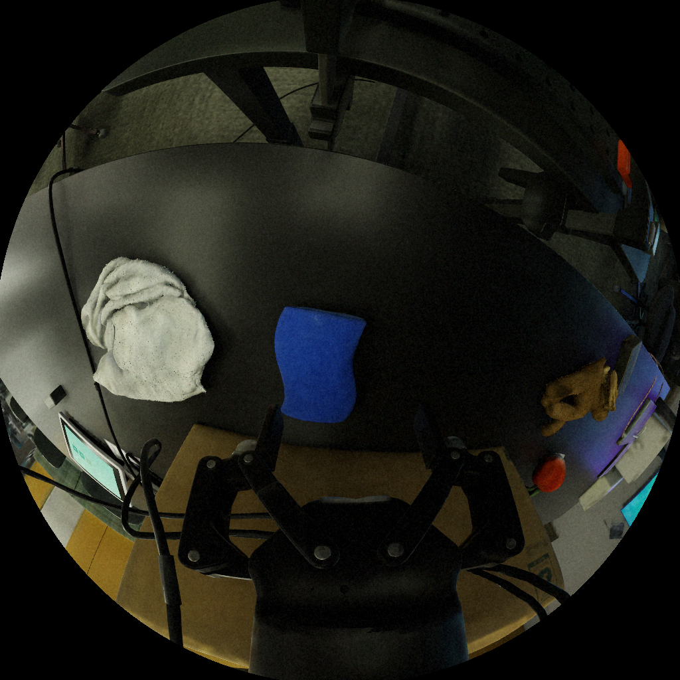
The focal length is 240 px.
Operator: distance camera the point at (284,101)
Robot: 56.8 centimeters
Operator: Which of these is closer to the viewer: the tablet at (113,477) or the blue sponge at (328,340)?
Robot: The blue sponge
Operator: Estimate how far the brown moose at (578,384) lies from the point at (362,345) in the physical scene.
Robot: 30.7 centimeters
Operator: Find the real distance, not the image one, between the tablet at (113,477) and the point at (413,337).
Robot: 75.0 centimeters
